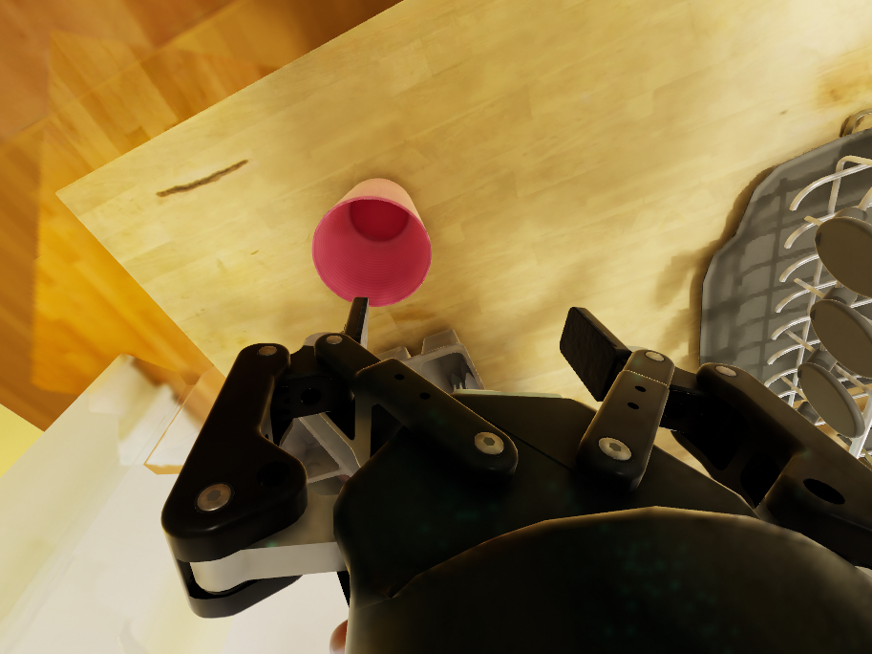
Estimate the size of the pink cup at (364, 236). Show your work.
Physical span ≈ 7.7 cm
Edges: (344, 196), (397, 302)
Span in the image = sqrt((397 - 344)^2 + (302 - 196)^2) = 119 px
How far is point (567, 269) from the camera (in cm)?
33.6
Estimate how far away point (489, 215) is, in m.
0.31
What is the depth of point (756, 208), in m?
0.29
